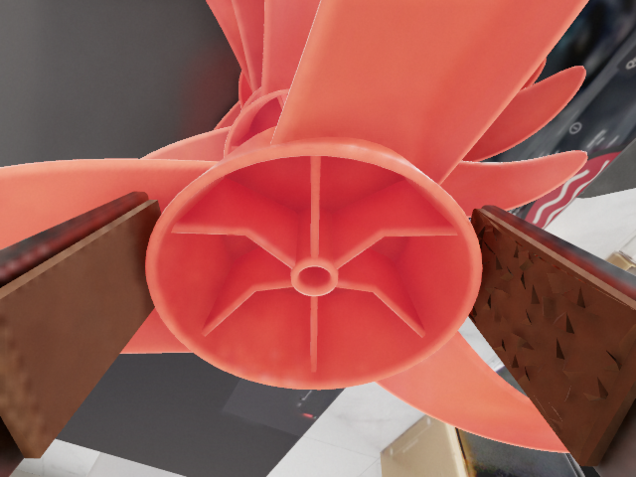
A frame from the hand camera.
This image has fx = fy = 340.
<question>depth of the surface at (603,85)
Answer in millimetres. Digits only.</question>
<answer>285</answer>
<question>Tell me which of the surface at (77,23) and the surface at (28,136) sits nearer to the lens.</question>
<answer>surface at (77,23)</answer>
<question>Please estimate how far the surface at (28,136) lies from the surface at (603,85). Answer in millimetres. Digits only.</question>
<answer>495</answer>
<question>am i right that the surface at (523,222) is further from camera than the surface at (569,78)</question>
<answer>No</answer>
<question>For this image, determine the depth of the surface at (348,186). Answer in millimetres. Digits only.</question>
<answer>99</answer>
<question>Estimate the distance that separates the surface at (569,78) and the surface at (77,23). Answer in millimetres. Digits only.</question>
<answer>350</answer>
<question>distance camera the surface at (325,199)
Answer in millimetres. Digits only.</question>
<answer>101</answer>
